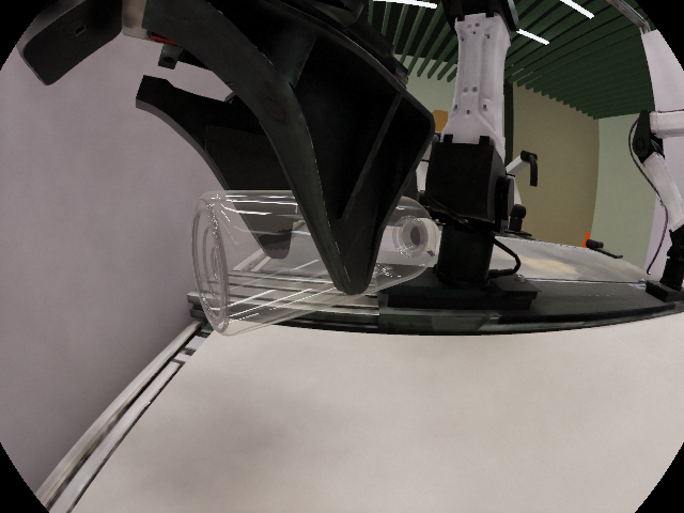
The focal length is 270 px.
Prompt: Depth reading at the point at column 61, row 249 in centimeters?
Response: 10.4 cm.

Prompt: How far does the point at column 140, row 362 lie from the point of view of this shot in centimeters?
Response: 18.2 cm.

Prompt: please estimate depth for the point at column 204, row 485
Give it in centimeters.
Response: 7.8 cm.

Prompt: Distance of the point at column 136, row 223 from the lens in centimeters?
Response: 18.0 cm.

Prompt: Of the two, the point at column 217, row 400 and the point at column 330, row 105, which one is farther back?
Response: The point at column 217, row 400.

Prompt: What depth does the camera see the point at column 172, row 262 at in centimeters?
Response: 23.9 cm.

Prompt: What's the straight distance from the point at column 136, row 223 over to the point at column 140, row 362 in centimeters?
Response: 12.4 cm.

